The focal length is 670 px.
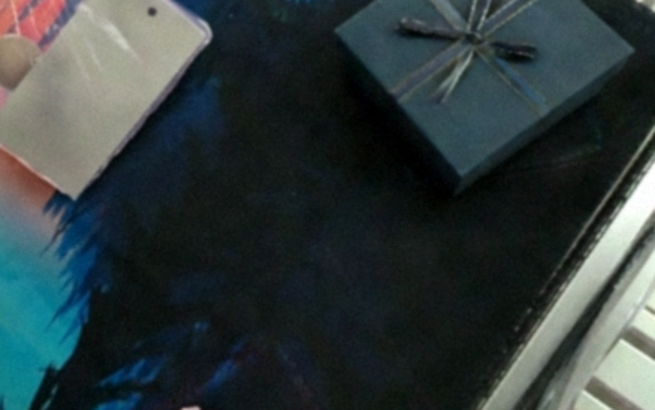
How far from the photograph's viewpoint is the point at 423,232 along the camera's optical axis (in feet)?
1.80

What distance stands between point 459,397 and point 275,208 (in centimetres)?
20.3

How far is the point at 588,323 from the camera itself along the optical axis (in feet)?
1.46

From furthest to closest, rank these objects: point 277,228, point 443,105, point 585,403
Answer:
1. point 277,228
2. point 443,105
3. point 585,403

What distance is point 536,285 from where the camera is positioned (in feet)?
1.75

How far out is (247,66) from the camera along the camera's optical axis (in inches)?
23.70

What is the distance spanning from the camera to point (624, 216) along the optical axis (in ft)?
1.53

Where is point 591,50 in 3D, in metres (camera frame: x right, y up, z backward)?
(0.184, 0.110, -0.492)

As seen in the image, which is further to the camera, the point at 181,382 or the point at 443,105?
the point at 181,382

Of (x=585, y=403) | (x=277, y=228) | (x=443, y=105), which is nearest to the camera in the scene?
(x=585, y=403)

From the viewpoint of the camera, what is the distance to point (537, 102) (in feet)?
1.60

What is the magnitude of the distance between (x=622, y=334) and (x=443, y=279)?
0.444 ft

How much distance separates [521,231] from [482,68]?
13.3 centimetres

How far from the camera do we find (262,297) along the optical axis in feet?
1.80

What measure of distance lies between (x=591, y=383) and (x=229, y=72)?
0.38m

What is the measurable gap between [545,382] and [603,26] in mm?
251

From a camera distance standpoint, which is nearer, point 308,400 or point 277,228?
point 308,400

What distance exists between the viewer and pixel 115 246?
1.877ft

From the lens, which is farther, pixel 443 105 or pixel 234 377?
pixel 234 377

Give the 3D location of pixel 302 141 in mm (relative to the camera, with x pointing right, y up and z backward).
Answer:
(-22, 55, -579)

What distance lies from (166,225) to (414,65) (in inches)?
9.79

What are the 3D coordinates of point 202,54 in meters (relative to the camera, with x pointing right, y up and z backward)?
(-0.117, 0.141, -0.610)

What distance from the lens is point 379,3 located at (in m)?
0.52
